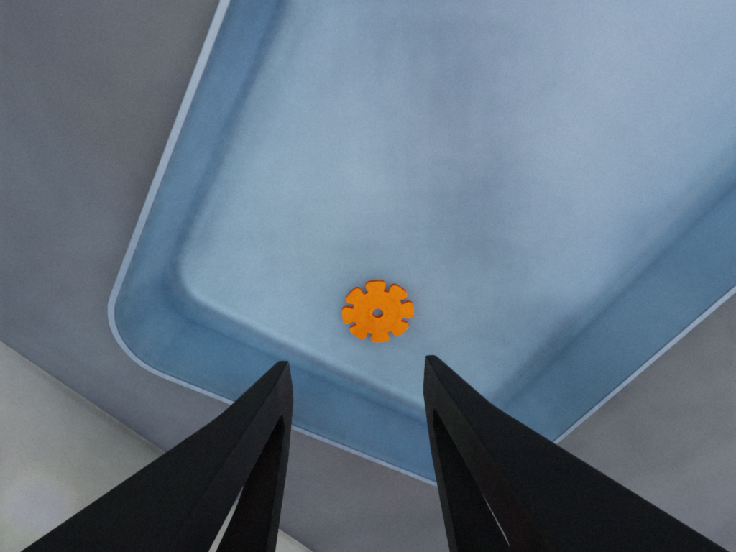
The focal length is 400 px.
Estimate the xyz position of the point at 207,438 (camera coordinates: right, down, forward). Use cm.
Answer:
(-2.8, 2.8, 7.0)

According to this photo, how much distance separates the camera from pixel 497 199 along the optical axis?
15.9 cm

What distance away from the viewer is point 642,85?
0.141 meters

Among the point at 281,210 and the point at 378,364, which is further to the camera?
the point at 378,364

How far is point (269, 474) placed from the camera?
0.095m

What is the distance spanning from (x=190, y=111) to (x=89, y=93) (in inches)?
2.44

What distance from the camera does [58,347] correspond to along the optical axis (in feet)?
0.629

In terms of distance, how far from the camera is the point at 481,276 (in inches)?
6.91

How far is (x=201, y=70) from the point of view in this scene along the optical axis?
0.104 meters

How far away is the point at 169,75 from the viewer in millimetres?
139

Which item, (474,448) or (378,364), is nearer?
(474,448)

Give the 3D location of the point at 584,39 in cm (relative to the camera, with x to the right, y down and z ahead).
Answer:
(7.3, -7.9, 13.4)

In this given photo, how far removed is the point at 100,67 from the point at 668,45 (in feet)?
0.637

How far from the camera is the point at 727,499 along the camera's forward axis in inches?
10.13

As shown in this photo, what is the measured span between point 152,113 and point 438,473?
0.151 meters

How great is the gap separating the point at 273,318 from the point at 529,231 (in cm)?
11.8

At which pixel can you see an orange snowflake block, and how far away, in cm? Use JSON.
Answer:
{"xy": [393, 300], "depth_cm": 17.8}

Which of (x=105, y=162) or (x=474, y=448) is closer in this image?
(x=474, y=448)
